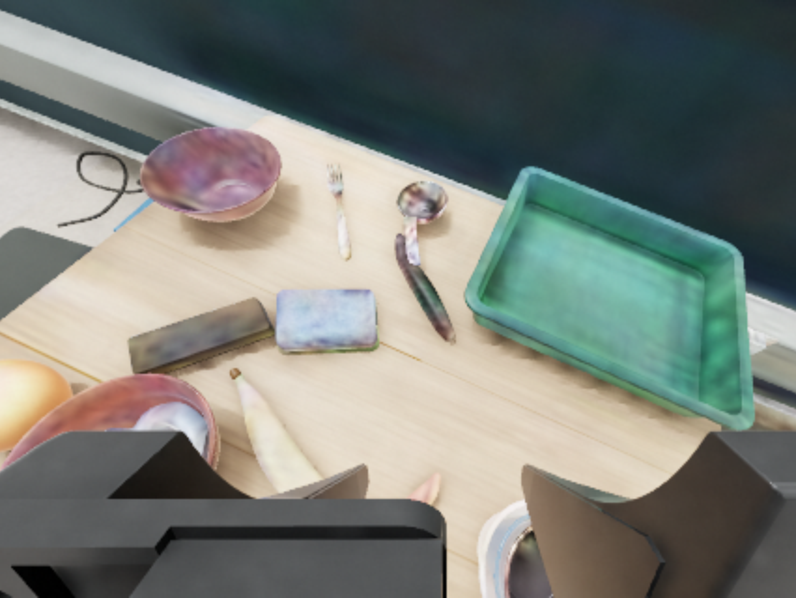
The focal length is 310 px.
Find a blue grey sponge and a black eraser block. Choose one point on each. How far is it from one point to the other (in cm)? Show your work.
Blue grey sponge: at (314, 309), depth ≈ 37.5 cm
Black eraser block: at (176, 342), depth ≈ 33.1 cm
Offset across the image ≈ 13.2 cm
Depth offset = 37.5 - 33.1 = 4.4 cm
Straight-line distance = sqrt(offset across the image^2 + depth offset^2) = sqrt(13.2^2 + 4.4^2) = 13.9 cm
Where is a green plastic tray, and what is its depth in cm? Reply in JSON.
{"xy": [574, 277], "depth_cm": 46.8}
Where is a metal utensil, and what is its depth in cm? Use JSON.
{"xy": [342, 232], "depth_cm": 44.7}
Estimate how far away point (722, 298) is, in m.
0.444
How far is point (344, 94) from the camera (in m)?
0.605
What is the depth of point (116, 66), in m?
0.698
